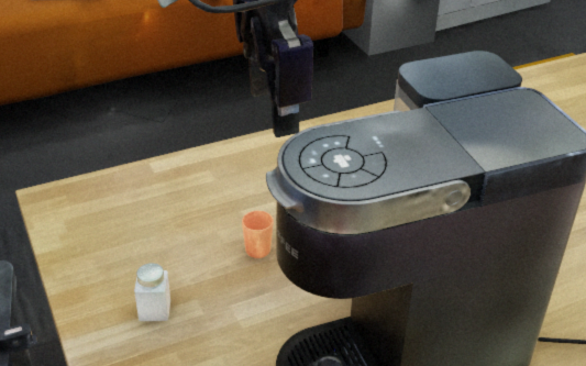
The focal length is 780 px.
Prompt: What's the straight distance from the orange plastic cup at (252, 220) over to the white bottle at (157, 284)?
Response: approximately 0.172 metres

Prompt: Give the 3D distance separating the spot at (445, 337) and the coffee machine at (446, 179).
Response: approximately 0.207 metres

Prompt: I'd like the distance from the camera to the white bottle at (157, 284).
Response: approximately 0.910 metres

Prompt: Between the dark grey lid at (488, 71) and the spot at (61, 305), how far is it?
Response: approximately 0.572 metres

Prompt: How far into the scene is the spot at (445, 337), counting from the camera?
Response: approximately 0.794 metres

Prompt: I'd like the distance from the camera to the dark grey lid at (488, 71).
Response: approximately 0.813 metres

